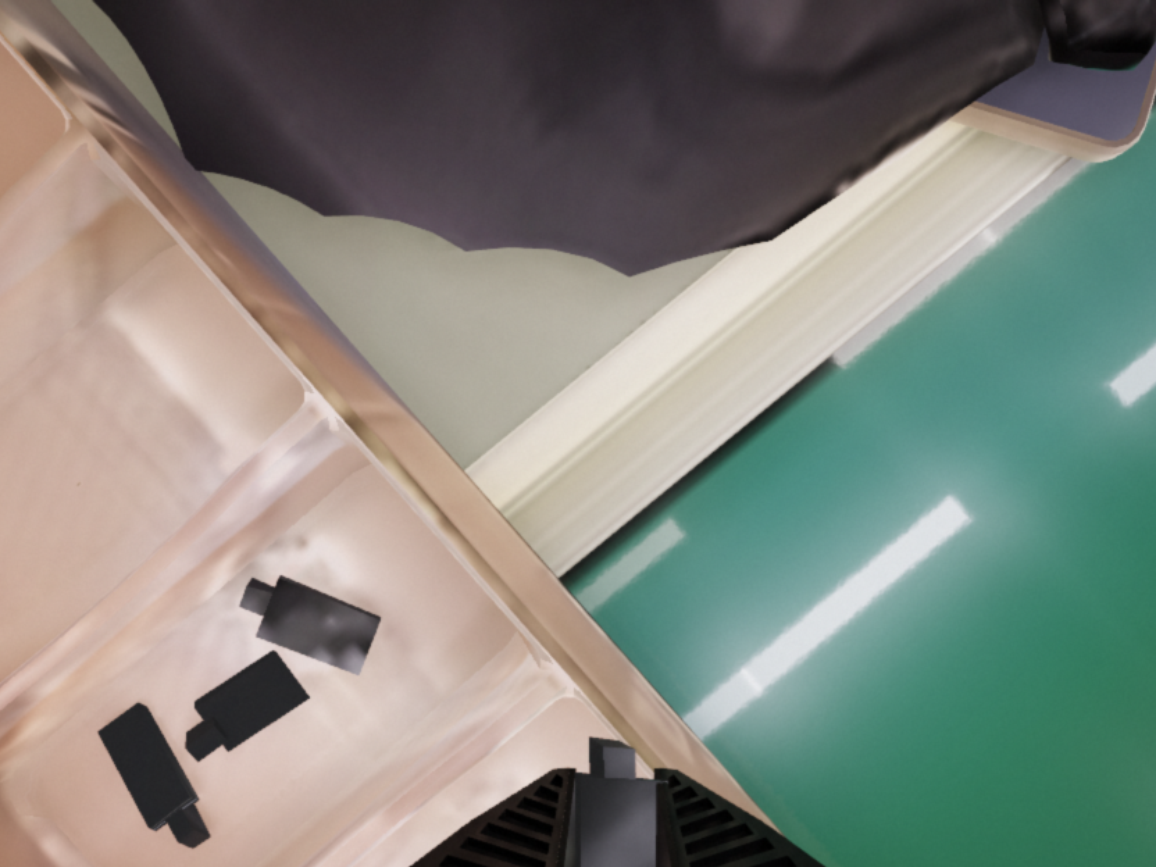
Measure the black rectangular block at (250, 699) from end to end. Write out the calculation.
Real size ~ 3.3 cm
Opposite edges: (184, 744), (291, 673)
Size in the image = sqrt((291 - 184)**2 + (744 - 673)**2) = 128 px
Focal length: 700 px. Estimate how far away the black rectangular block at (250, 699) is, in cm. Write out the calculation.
Distance = focal length * real size / size in the image = 700 * 3.3 / 128 = 18.0 cm
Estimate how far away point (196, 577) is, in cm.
17.2
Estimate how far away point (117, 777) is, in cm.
19.1
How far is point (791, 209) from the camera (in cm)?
17.2
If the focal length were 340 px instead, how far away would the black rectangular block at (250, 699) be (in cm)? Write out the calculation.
Distance = focal length * real size / size in the image = 340 * 3.3 / 128 = 8.8 cm
